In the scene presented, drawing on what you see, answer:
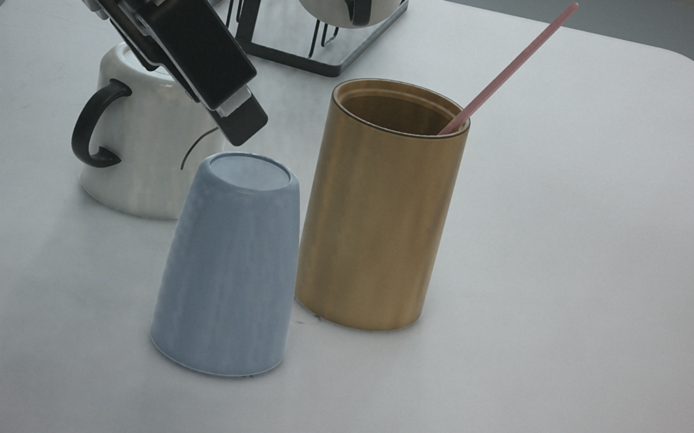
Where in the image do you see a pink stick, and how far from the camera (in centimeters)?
(521, 59), 98.5 centimeters

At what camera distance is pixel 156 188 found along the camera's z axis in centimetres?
110.6

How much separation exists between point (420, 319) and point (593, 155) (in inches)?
14.11

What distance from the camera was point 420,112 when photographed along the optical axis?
1054 mm

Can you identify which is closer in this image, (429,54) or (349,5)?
(349,5)

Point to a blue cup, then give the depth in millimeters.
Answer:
(245, 205), 921 millimeters

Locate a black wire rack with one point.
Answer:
[323,69]

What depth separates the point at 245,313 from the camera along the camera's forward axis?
0.941m

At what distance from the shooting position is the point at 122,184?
110.7 centimetres

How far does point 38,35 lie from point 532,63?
44.3 centimetres

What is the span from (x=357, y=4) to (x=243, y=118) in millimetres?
537

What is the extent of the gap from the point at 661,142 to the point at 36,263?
1.974 ft

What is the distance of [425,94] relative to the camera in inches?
41.43

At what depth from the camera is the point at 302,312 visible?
1043 millimetres

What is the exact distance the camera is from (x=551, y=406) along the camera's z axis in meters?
1.002

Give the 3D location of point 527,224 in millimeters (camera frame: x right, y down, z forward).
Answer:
(127, 6, 1226)

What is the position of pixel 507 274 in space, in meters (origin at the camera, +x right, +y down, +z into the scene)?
(0.105, 0.038, 1.147)

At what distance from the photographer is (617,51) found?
1.623 metres

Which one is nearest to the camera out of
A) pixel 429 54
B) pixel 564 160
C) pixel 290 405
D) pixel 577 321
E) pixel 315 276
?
pixel 290 405

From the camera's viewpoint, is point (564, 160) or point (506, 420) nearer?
point (506, 420)
